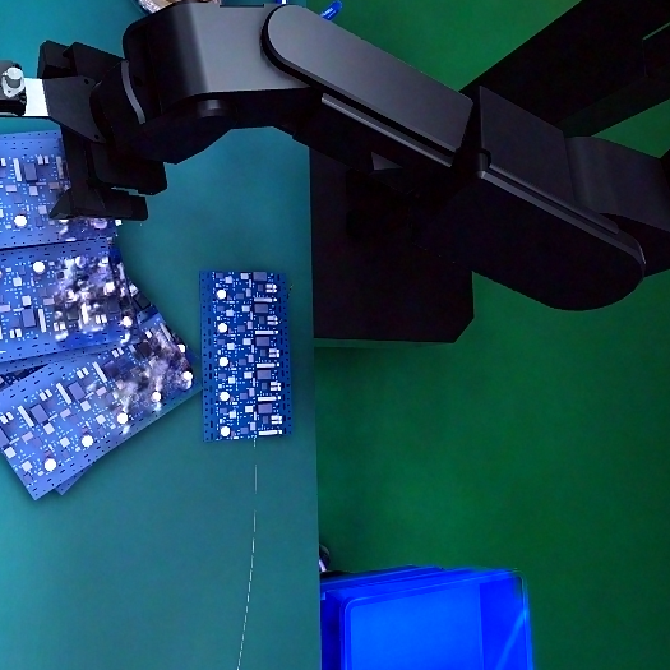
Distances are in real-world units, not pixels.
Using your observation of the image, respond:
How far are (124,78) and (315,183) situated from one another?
0.913 metres

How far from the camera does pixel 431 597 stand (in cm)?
85.0

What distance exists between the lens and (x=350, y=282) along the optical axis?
1.260 m

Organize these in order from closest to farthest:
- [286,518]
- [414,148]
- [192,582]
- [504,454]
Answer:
[414,148]
[192,582]
[286,518]
[504,454]

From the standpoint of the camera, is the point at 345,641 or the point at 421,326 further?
the point at 421,326

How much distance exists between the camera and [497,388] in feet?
5.718

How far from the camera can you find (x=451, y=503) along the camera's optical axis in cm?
163.0

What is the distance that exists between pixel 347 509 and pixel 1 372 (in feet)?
3.642

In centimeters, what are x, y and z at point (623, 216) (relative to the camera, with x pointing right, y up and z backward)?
(19.7, 8.2, -40.7)

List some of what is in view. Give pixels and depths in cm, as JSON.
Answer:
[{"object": "blue circuit board", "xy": [252, 349], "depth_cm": 64.6}]

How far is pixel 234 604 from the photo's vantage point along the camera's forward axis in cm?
61.7

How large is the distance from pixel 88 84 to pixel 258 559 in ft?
1.629

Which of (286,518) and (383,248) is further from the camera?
(383,248)

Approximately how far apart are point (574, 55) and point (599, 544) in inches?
61.77

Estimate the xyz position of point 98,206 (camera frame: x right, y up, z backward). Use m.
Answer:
(-0.170, 0.093, -0.397)

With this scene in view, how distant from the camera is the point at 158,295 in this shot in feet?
1.997

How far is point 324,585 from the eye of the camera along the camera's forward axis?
0.851 m

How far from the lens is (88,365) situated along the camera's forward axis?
54.3cm
